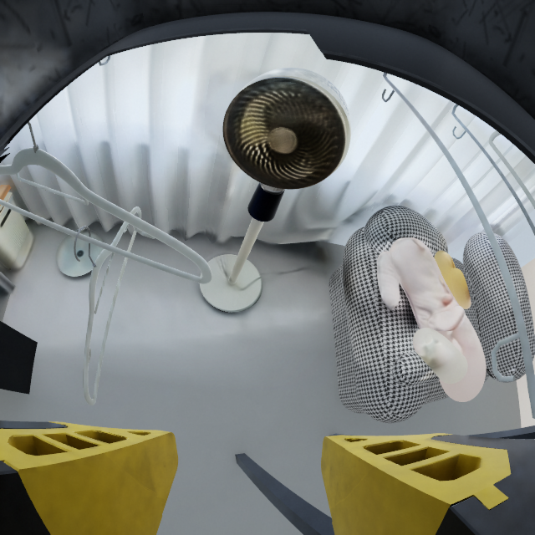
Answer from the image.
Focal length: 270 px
The distance separating the grey wire hanger at pixel (491, 235) from the fingertips is 185mm.
The distance from the fingertips to the white hanger at pixel (87, 351) is 376mm.
The along-axis distance from the fingertips to the surface at (17, 155) works out to 83mm.
The gripper is lined up with the surface at (500, 171) once it moves 322mm right and 202mm up.
